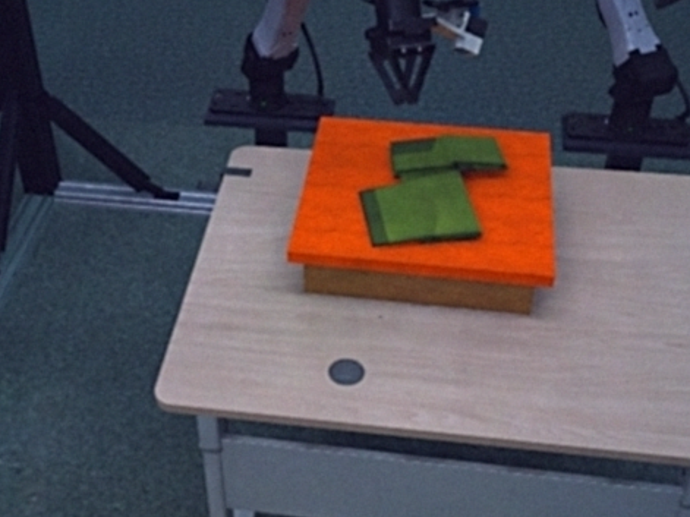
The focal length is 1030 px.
closer to viewer the point at 180,254 vs the wooden platform near 318,227 = the wooden platform near 318,227
closer to viewer the point at 449,462 vs the point at 49,481 = the point at 449,462
the green cloth near 418,208 / the point at 449,462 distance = 0.39 meters
depth to the green cloth near 418,208 = 1.48 meters
